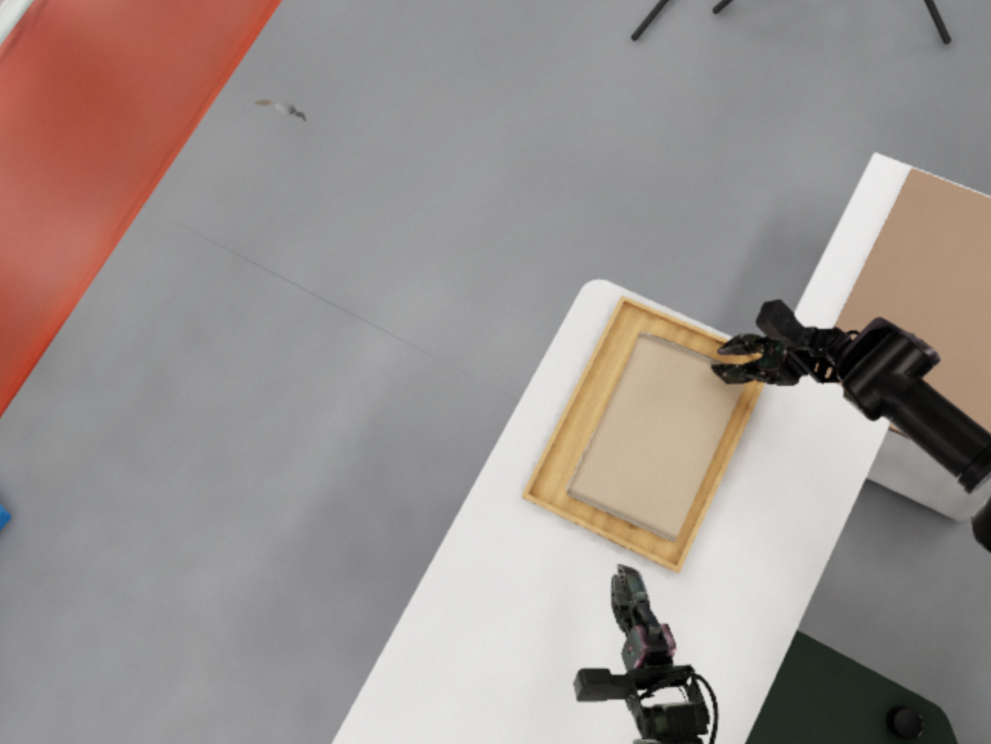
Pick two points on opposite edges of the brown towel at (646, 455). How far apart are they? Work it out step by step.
Actual span: about 33.5 cm
Edge pixels: (619, 517), (693, 350)
Span in the image = sqrt((693 - 619)^2 + (517 - 350)^2) = 183 px
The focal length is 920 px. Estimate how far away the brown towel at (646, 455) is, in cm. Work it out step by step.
Distance from the camera = focal length * actual span / span in the image = 920 * 33.5 / 183 = 168.4 cm
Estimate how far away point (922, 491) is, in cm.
222.2
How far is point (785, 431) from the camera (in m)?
1.627
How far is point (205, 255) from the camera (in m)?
2.778
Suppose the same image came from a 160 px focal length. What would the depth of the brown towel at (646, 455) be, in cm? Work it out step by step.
Distance from the camera = focal length * actual span / span in the image = 160 * 33.5 / 183 = 29.3 cm
